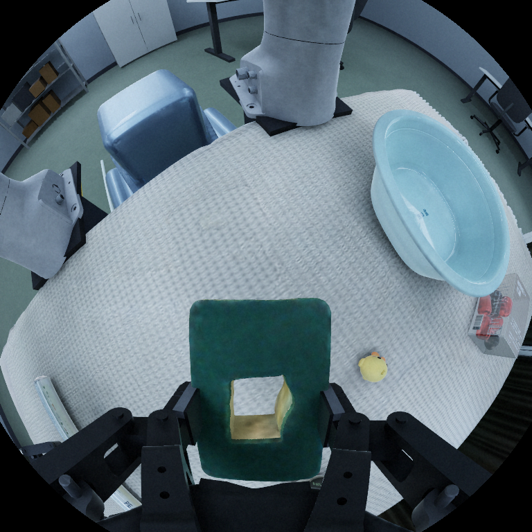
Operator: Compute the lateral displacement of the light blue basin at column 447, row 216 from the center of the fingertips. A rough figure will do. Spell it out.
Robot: thirty-one centimetres right
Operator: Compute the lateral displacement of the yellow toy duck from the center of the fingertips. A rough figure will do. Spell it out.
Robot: twelve centimetres right
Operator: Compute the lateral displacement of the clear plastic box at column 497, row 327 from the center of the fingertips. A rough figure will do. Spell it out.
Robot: thirty-three centimetres right
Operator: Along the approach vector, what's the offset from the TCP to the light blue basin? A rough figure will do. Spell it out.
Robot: sixteen centimetres
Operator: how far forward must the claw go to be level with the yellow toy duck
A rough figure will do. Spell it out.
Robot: eight centimetres
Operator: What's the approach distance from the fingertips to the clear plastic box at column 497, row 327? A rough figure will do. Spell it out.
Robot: six centimetres
